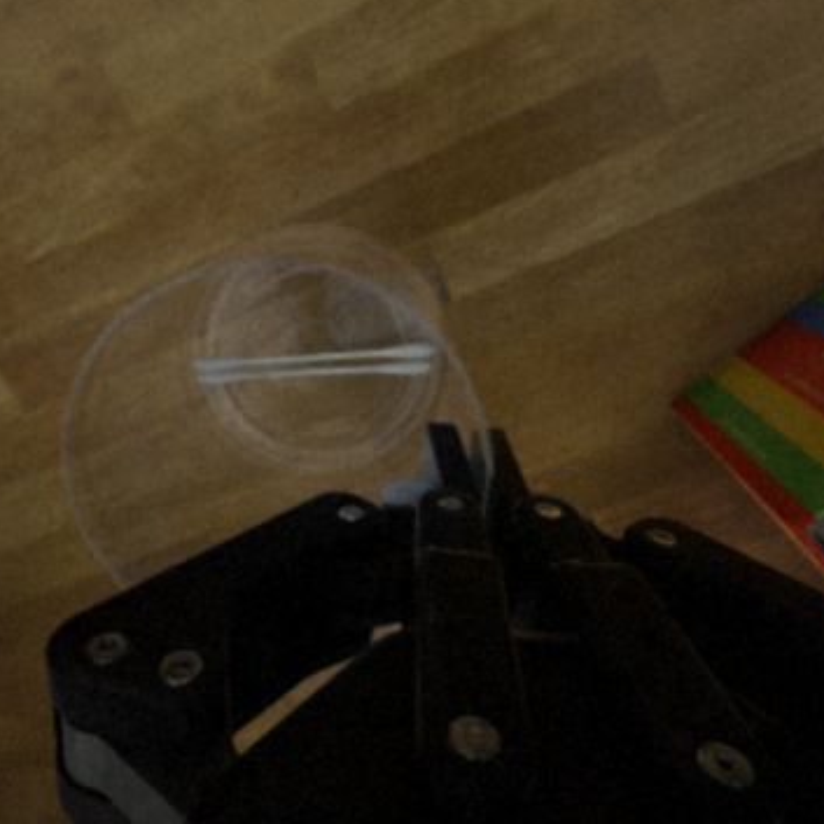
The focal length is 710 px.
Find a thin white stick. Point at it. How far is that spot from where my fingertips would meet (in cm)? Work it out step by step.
Where the fingertips would meet: at (459, 462), depth ~ 17.4 cm
Thin white stick: at (220, 362), depth ~ 23.2 cm
Ahead = object depth - fingertip depth = 23.2 - 17.4 = 5.8 cm
Right of the fingertips ~ -6.8 cm
Down from the fingertips ~ -2.7 cm
Total distance = sqrt(ahead**2 + right**2 + down**2) = sqrt(5.8**2 + (-6.8)**2 + (-2.7)**2) = 9.3 cm
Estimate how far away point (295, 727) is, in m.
0.081
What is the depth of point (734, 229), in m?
0.255
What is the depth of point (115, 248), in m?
0.275
